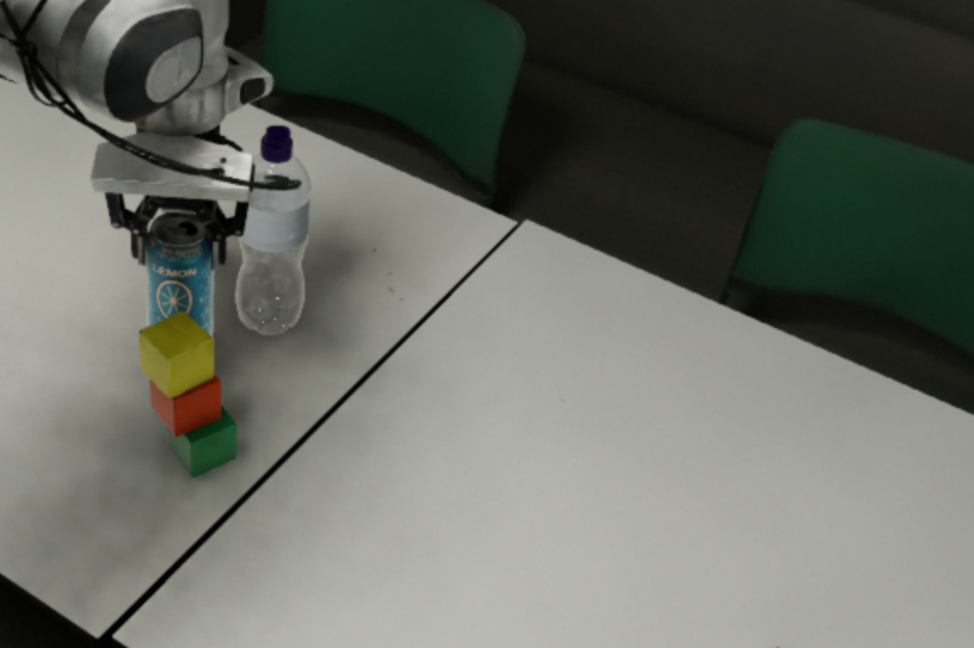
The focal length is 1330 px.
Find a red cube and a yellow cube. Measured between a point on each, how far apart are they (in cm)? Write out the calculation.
Red cube: pixel (186, 407), depth: about 123.4 cm
Yellow cube: pixel (174, 352), depth: about 119.6 cm
Offset in the image plane: about 5.4 cm
Depth offset = 123.4 - 119.6 = 3.8 cm
Total distance = sqrt(offset in the image plane^2 + depth offset^2) = sqrt(5.4^2 + 3.8^2) = 6.6 cm
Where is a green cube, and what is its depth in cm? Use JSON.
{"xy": [210, 451], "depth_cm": 126.9}
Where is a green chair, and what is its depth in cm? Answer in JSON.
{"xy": [910, 230], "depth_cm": 181.5}
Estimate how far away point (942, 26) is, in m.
2.31
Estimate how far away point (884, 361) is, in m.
2.01
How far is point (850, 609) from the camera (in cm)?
121.5
